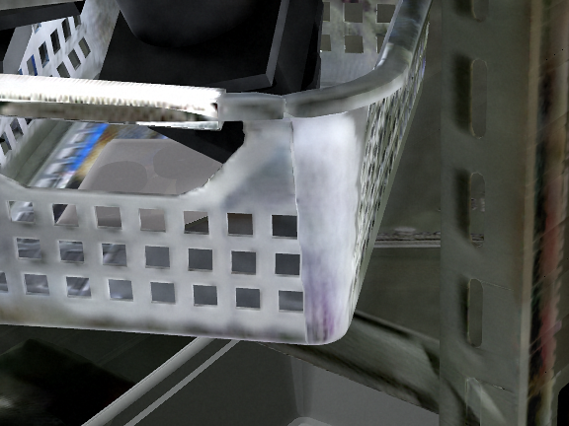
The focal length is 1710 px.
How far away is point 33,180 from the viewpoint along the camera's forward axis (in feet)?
2.464

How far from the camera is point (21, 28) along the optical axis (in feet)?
2.106

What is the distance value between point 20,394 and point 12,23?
0.434 metres

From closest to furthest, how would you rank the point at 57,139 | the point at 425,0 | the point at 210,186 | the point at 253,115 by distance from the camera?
the point at 253,115 < the point at 210,186 < the point at 425,0 < the point at 57,139

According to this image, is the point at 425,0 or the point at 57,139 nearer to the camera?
the point at 425,0

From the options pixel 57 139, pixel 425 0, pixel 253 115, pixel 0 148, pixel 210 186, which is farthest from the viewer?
pixel 57 139

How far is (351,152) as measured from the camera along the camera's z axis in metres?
0.581

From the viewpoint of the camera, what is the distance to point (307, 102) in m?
0.549

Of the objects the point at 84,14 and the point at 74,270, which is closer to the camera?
the point at 74,270

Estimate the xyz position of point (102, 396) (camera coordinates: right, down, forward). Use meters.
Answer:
(-0.107, 0.109, 1.008)

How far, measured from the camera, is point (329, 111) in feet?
1.804

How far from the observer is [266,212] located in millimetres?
589

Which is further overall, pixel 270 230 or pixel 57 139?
pixel 57 139

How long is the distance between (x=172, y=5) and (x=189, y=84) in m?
0.028

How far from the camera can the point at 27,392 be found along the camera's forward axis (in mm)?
1013

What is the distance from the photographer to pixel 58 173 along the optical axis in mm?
757

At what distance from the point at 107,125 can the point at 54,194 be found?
204 mm

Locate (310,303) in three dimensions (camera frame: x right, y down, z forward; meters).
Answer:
(0.009, 0.032, 0.608)

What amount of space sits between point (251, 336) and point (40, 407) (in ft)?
1.294

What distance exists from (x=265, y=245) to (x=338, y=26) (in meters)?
0.251

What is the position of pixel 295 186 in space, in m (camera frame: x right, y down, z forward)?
(0.004, -0.009, 0.580)

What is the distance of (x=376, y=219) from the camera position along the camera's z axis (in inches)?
26.70

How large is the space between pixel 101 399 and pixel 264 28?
467mm
